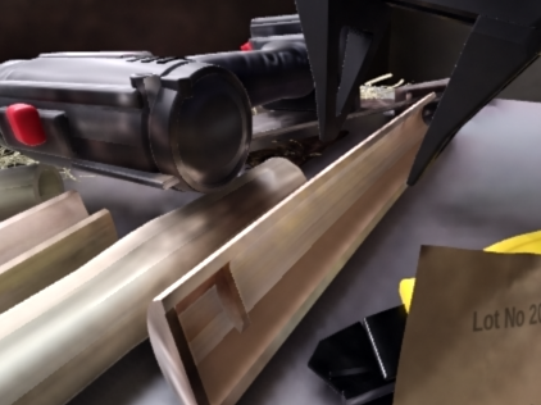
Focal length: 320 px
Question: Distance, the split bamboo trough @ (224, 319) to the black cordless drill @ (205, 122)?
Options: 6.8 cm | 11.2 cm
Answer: 6.8 cm

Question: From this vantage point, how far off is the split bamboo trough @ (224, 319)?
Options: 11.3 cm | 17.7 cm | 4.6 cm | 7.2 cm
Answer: 11.3 cm

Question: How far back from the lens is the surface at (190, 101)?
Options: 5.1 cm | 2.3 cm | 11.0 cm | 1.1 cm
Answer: 11.0 cm

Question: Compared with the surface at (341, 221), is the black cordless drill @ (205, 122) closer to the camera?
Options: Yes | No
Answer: Yes

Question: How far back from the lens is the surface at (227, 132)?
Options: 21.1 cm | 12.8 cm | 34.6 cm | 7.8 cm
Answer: 12.8 cm

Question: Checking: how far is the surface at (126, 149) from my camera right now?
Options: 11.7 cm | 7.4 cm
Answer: 11.7 cm

